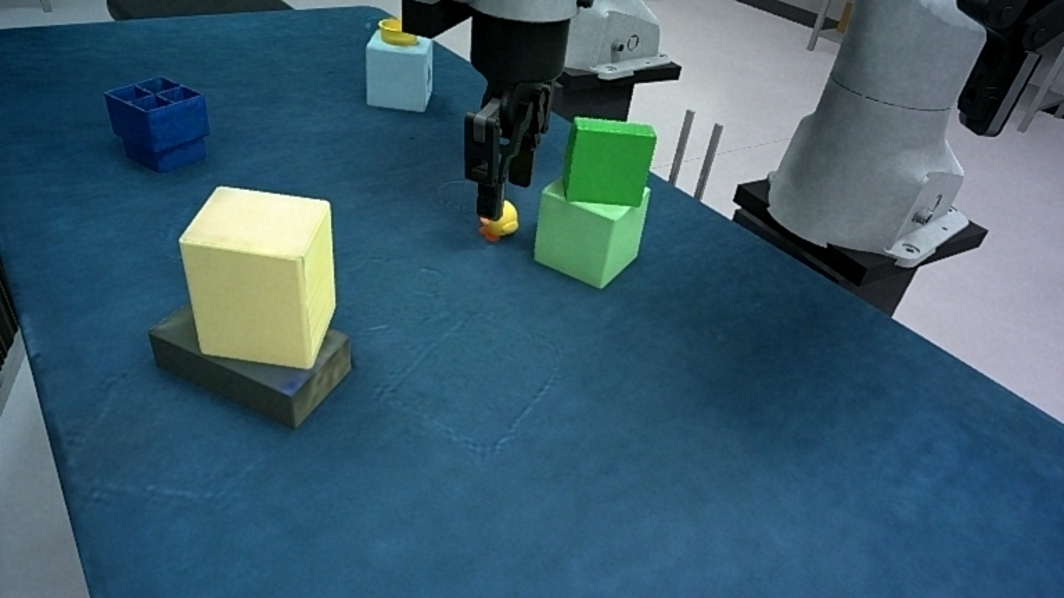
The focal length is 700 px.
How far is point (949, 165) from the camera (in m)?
0.674
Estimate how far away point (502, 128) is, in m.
0.562
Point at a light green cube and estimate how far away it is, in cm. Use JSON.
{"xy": [606, 240], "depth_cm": 57.0}
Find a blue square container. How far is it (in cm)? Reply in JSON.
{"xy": [161, 116], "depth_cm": 63.5}
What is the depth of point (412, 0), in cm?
51.4
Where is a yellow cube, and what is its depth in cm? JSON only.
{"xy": [263, 266], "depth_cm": 39.2}
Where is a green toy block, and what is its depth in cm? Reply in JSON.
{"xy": [608, 166], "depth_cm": 55.2}
